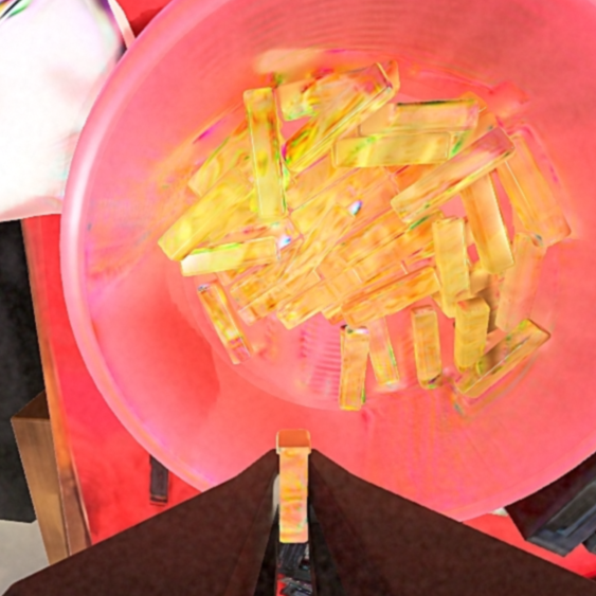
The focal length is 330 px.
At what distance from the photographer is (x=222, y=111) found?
0.343 ft

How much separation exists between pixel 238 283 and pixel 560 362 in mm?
119

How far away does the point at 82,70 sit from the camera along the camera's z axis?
0.264ft

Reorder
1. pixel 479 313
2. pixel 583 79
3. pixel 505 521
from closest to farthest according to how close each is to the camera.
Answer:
pixel 583 79, pixel 479 313, pixel 505 521

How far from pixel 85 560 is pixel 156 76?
88 mm

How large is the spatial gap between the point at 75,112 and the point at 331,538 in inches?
4.42

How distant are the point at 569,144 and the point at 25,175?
152mm

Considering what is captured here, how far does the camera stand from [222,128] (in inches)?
4.44

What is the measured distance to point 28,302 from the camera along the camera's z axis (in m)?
0.409

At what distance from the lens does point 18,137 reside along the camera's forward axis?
0.265 feet

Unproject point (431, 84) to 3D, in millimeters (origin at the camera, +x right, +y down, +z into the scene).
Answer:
(44, -71, 111)

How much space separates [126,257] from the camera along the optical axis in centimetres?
10.4

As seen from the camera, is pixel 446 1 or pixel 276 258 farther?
pixel 276 258

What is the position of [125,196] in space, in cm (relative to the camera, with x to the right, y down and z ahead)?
(-5.0, -2.9, 9.3)

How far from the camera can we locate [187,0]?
67 millimetres

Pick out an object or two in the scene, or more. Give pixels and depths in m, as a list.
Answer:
- translucent yellow block [323,134]: 0.099 m

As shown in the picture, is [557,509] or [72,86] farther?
[557,509]

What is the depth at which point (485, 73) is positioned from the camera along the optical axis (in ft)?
0.322
